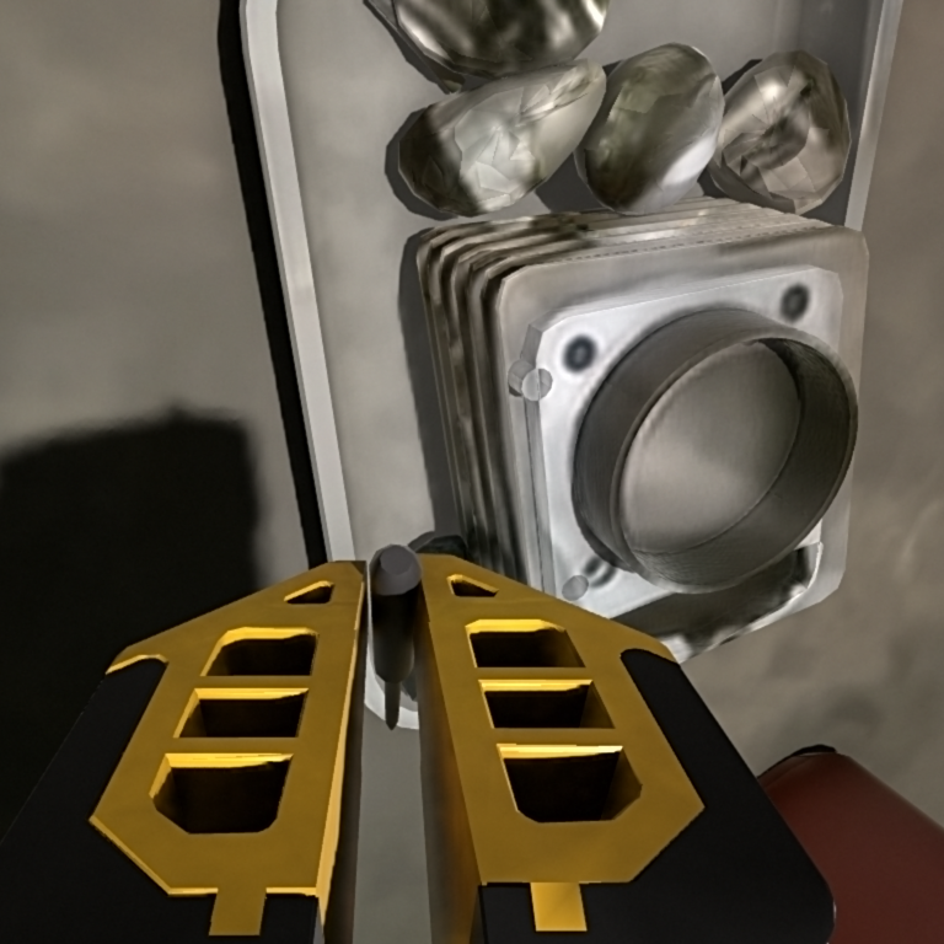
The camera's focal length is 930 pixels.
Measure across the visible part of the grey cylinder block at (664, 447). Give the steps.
Real size ~ 13.2 cm
Edge pixels: (637, 215), (689, 658)
Size in the image = sqrt((689 - 637)**2 + (658 - 215)**2) = 446 px
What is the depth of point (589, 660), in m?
0.097
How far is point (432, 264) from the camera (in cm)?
26.2
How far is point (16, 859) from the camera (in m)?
0.070
